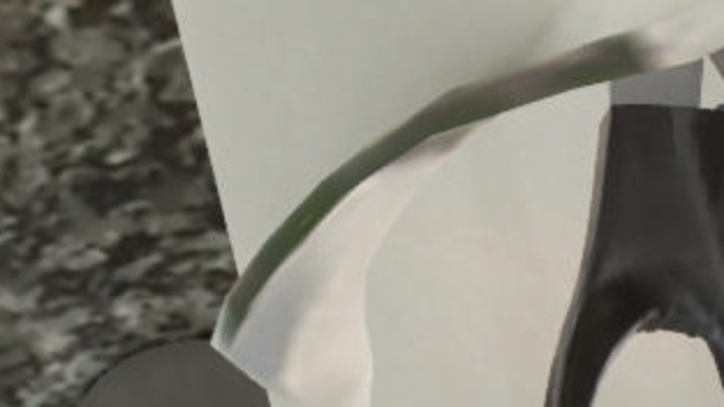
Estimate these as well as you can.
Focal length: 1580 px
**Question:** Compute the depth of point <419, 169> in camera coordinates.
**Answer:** Approximately 4.4 inches

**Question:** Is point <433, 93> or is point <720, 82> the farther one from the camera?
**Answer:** Point <720, 82>

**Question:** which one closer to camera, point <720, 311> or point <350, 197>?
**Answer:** Point <350, 197>

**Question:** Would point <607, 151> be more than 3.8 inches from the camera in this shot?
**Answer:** Yes

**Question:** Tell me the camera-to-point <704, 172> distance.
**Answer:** Approximately 7.3 inches

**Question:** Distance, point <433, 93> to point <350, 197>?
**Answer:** Approximately 0.6 inches

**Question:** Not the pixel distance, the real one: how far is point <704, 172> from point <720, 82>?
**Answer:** Approximately 2.9 inches

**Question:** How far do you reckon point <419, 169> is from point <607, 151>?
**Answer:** Approximately 3.2 inches

